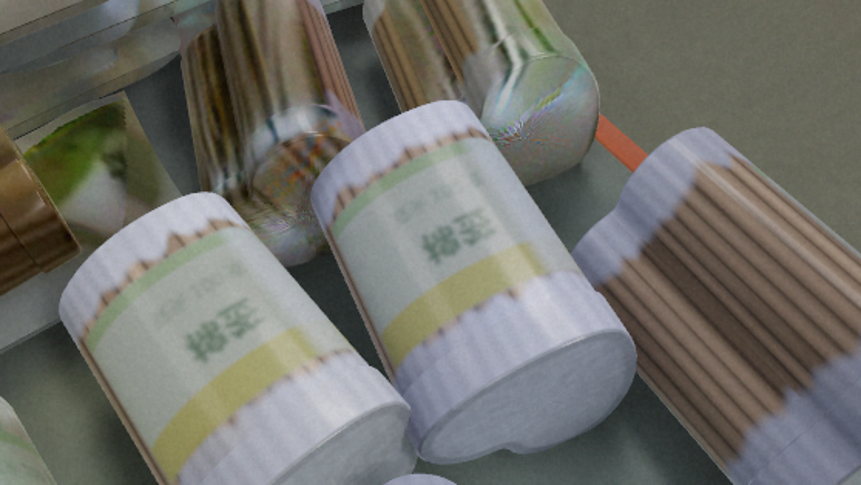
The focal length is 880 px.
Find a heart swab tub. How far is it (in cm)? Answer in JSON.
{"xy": [730, 257], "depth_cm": 18.5}
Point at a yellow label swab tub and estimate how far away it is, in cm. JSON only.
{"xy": [465, 237], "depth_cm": 19.2}
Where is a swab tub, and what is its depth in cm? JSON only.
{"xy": [422, 16], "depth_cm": 26.2}
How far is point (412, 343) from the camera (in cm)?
18.6
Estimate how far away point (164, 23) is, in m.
0.295
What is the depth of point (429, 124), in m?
0.214
